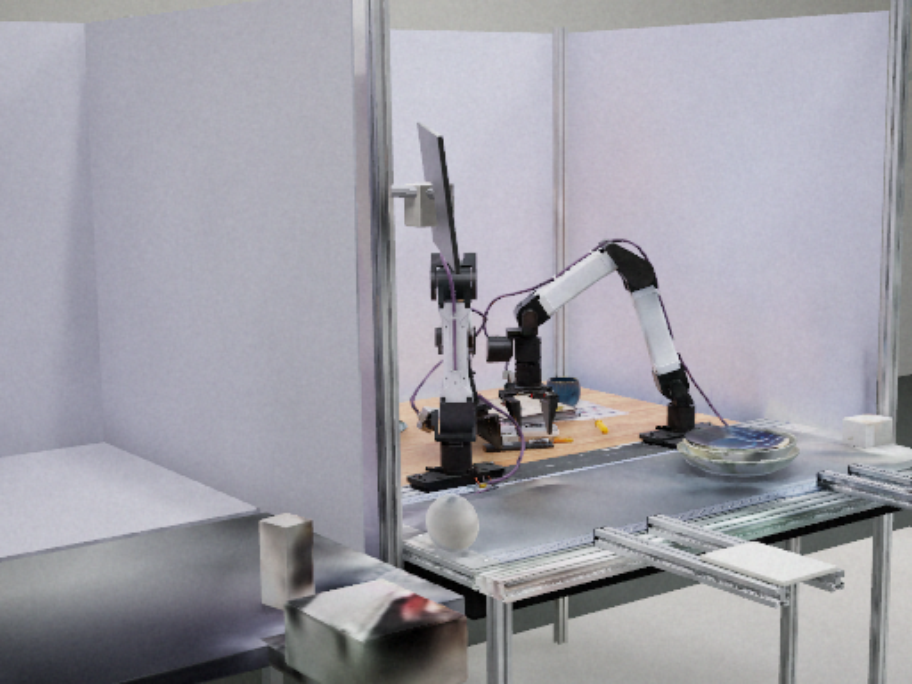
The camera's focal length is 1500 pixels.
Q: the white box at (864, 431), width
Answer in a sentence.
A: It measures about 0.3 feet.
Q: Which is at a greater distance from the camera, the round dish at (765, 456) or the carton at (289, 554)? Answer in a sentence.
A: That would be the round dish.
